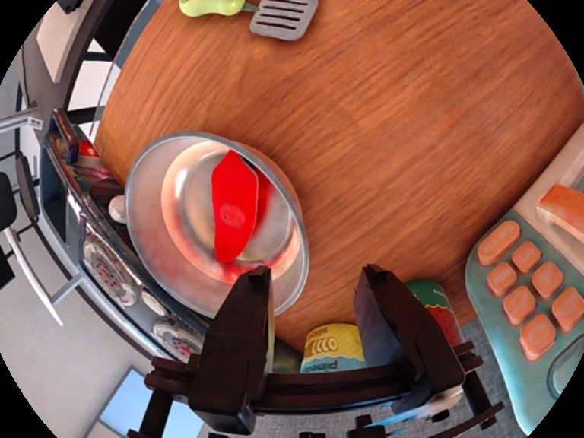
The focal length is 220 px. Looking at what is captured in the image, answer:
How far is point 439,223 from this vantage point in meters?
0.13

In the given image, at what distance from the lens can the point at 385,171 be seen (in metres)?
0.12

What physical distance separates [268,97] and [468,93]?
0.12m

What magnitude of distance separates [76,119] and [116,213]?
36.3 cm

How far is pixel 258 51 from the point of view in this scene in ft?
0.34

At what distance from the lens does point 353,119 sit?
4.42 inches

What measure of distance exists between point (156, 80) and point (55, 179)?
0.687ft

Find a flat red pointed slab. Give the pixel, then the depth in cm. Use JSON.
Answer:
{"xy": [228, 187], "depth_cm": 12.5}

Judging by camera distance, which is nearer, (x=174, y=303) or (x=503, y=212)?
(x=503, y=212)

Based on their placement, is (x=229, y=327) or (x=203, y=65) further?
(x=203, y=65)

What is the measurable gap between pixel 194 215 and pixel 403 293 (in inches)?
5.94

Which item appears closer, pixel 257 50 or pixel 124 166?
pixel 257 50

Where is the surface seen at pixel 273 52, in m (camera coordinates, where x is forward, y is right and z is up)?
(0.103, -0.011, 0.096)

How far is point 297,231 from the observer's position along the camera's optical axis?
0.14 m

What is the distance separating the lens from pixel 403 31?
0.269ft

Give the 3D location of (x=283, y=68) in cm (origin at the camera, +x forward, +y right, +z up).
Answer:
(10.6, -0.5, 8.6)

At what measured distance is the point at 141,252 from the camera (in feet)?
0.41

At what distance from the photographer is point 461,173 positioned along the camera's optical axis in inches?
4.30
